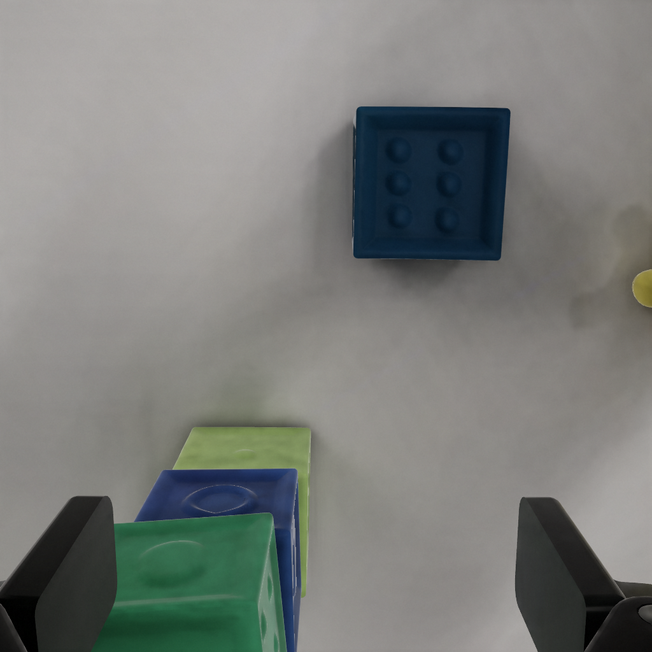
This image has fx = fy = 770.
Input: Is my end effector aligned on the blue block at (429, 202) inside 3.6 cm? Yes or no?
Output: No.
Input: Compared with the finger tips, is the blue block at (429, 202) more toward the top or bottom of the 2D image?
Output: Top.
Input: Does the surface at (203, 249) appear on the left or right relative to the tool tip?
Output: Left.
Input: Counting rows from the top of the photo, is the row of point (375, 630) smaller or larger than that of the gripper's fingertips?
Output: Larger.
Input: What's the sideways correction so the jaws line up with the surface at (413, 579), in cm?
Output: 4.4 cm to the right.
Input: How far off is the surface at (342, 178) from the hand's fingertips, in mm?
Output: 201 mm.
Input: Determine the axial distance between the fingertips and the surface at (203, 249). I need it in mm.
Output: 191 mm.
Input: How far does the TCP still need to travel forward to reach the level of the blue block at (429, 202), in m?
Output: 0.138 m.
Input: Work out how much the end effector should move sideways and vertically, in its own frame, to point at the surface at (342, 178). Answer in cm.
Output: 0.9 cm to the right / 6.2 cm up.
